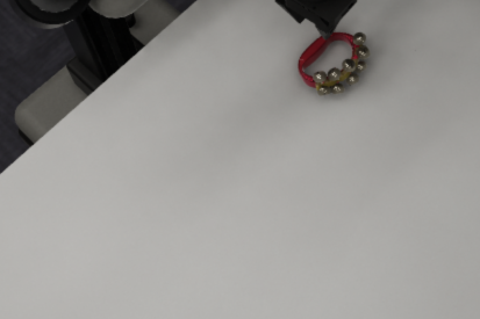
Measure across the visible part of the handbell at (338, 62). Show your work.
Physical size ≈ 10.4 cm
Edges: (298, 73), (370, 54)
Size in pixels = sqrt((370 - 298)^2 + (73 - 54)^2) = 74 px
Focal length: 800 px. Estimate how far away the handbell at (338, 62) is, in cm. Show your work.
Distance from the camera = focal length * physical size / size in pixels = 800 * 10.4 / 74 = 112.4 cm
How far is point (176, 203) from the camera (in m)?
1.090
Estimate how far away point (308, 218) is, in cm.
105.6
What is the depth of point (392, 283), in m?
1.002
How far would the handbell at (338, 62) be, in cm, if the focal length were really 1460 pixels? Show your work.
Distance from the camera = focal length * physical size / size in pixels = 1460 * 10.4 / 74 = 205.2 cm
